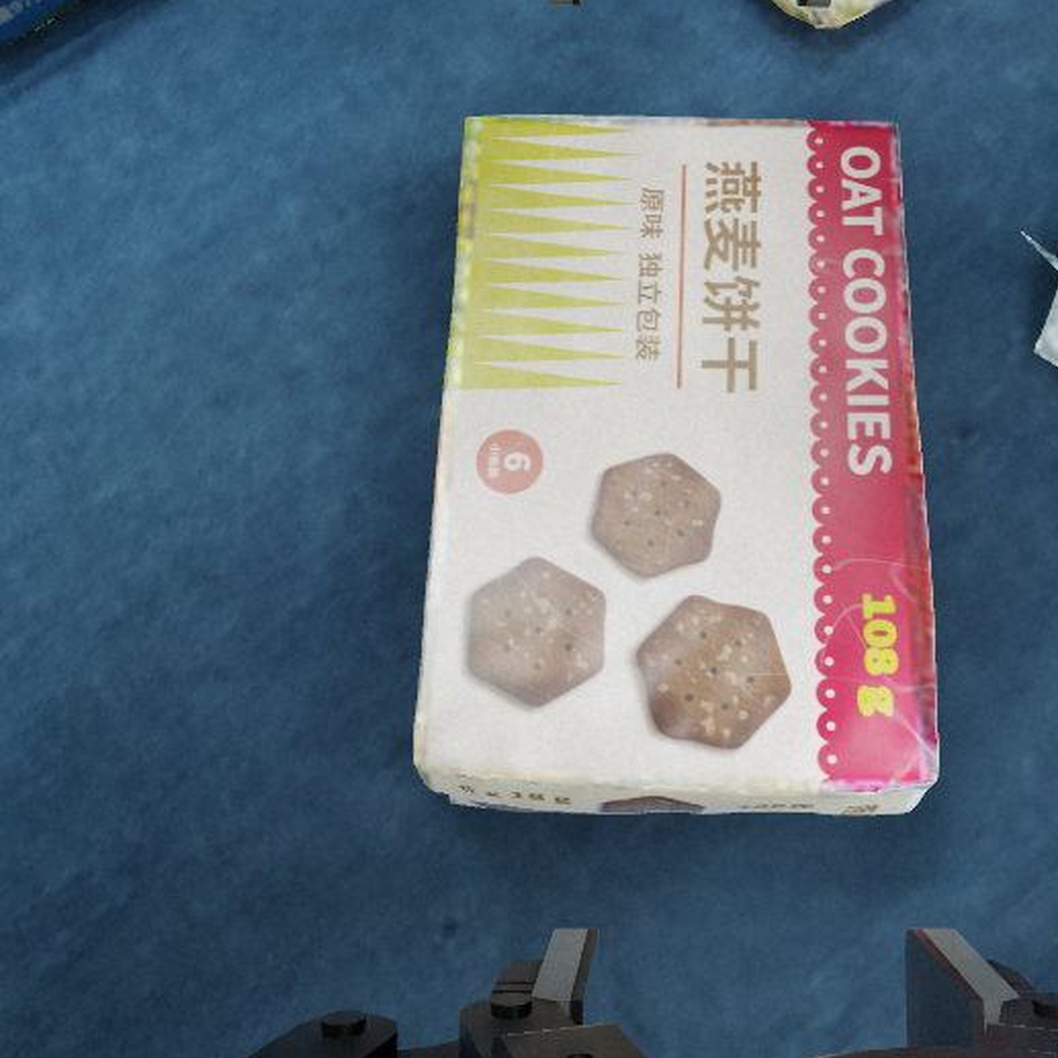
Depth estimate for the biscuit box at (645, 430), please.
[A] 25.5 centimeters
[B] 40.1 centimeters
[A] 25.5 centimeters

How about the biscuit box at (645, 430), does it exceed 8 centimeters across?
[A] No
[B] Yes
[B] Yes

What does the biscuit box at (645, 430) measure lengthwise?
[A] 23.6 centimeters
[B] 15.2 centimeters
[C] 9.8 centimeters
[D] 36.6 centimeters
[B] 15.2 centimeters

